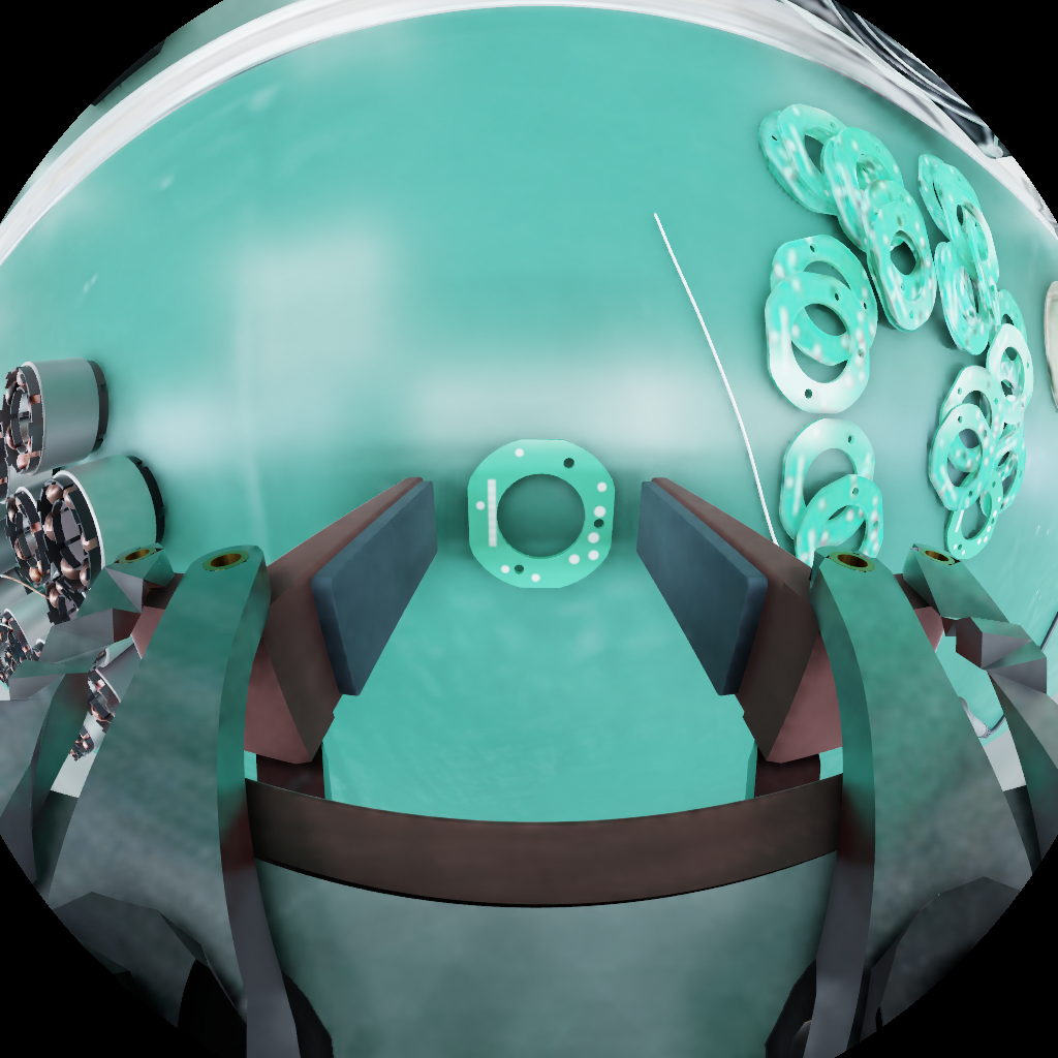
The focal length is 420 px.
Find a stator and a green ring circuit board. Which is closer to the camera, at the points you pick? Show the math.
Stator: at (74, 428), depth ≈ 8.8 cm
Green ring circuit board: at (535, 571), depth ≈ 12.1 cm
Comparison: 8.8 < 12.1
Answer: stator
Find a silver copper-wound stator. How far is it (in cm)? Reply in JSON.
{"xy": [86, 540], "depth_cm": 8.0}
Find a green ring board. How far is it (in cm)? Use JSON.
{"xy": [952, 495], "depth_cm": 10.7}
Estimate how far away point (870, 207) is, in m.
0.070
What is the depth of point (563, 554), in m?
0.119
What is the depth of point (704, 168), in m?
0.083
